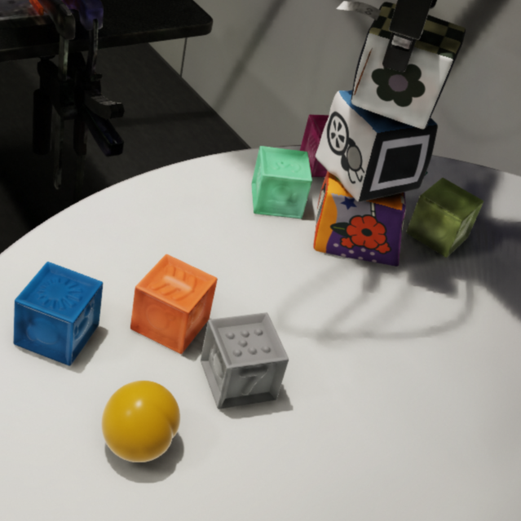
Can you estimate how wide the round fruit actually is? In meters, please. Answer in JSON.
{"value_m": 0.056}
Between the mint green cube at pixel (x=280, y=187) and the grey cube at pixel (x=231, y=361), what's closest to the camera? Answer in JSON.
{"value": "grey cube"}
